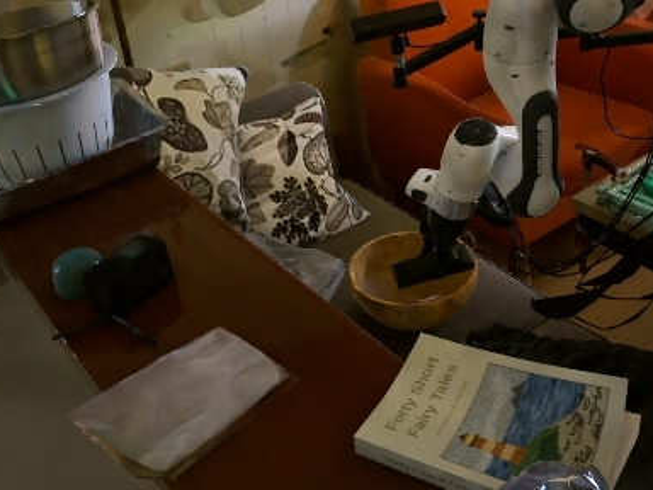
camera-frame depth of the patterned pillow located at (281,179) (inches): 81.9
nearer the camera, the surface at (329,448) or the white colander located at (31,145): surface at (329,448)
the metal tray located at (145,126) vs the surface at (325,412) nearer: surface at (325,412)
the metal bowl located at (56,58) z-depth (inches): 40.9
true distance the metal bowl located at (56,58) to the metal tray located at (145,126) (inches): 8.2
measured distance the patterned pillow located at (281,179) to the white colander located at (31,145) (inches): 41.0
